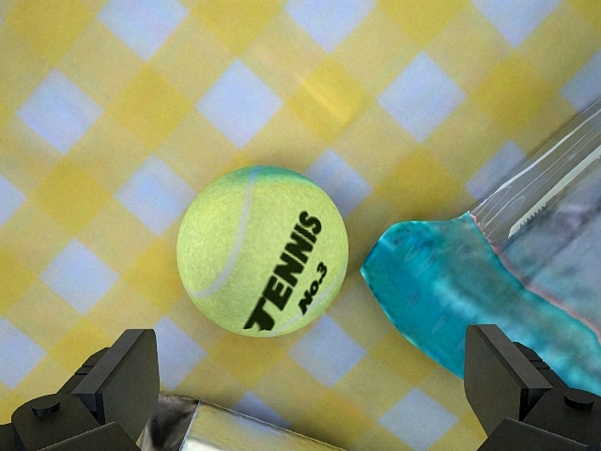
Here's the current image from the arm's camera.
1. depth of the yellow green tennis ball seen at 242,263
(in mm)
171 mm
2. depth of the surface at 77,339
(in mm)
248 mm
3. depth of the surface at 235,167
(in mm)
231 mm
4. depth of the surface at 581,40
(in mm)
217 mm
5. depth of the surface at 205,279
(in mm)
177 mm
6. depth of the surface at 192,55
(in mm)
222 mm
